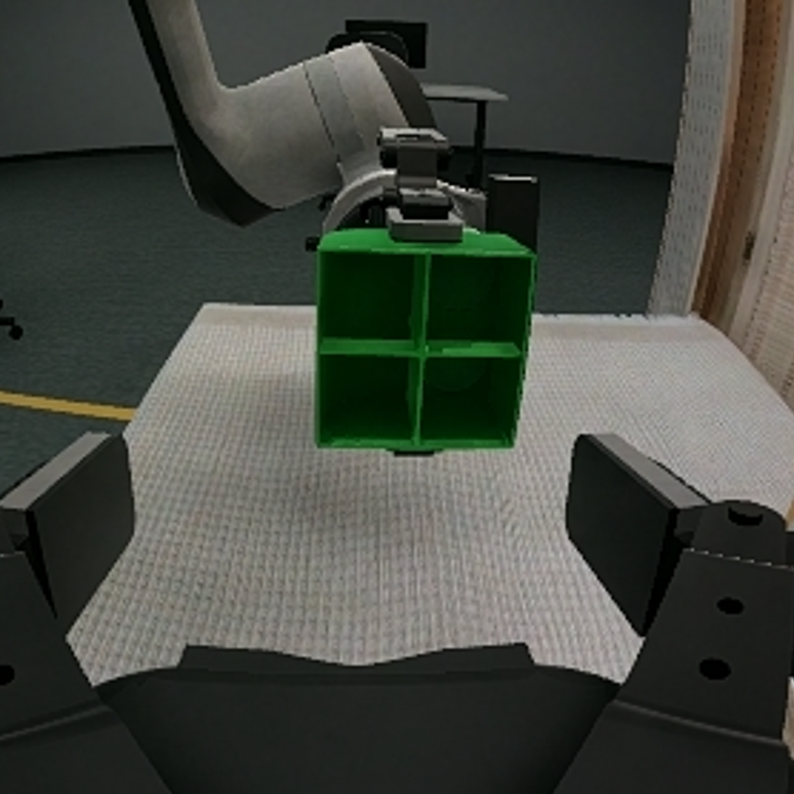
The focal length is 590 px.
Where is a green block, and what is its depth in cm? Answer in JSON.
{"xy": [395, 329], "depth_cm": 20.8}
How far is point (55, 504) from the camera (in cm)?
7.5
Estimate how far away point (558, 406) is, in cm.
57.8
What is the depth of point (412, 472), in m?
0.49
